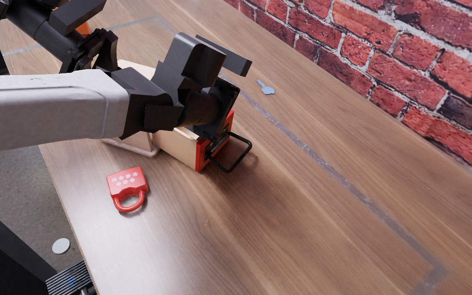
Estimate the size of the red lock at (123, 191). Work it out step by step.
Actual size ≈ 6.4 cm
Edges: (111, 196), (146, 184)
Size in pixels = √((146 − 111)² + (196 − 184)²) = 37 px
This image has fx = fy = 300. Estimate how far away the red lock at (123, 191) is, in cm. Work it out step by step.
Distance from the camera = focal length × actual size ÷ size in pixels = 300 × 6.4 ÷ 37 = 51.9 cm
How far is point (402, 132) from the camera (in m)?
0.73
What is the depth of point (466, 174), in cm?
65.4
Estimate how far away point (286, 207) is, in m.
0.58
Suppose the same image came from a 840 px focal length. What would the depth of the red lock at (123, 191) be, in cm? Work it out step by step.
Distance from the camera = focal length × actual size ÷ size in pixels = 840 × 6.4 ÷ 37 = 145.3 cm
